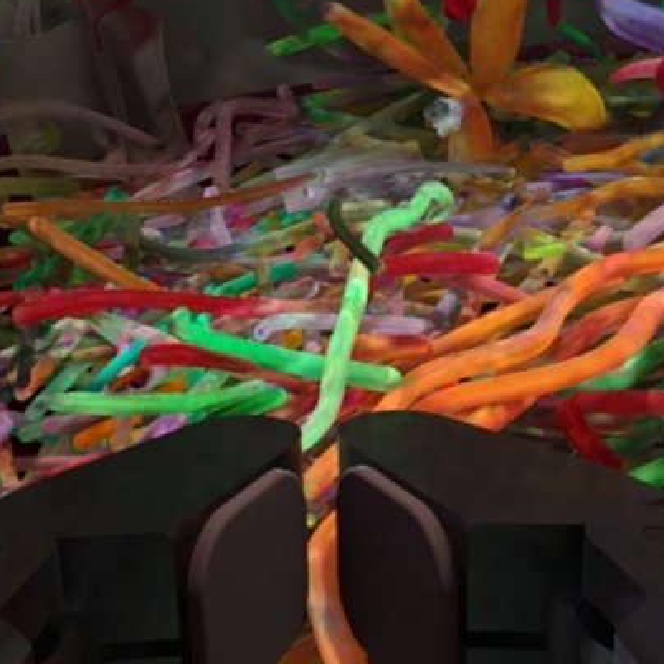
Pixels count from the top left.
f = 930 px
How far does the yellow orange flower near column 407, row 52 lie from the point of view of this shot? Looks like 13.6 inches.
whats closer to the camera the spot at column 443, row 156 or the spot at column 550, row 615 The spot at column 550, row 615 is nearer.
What distance separates the spot at column 597, row 484 from the camera? 5.1 inches from the camera.
Need to know if the spot at column 460, row 428 is further from the camera than the spot at column 349, row 400. no
Less than 8.1 inches between the lens and the spot at column 162, row 473? yes
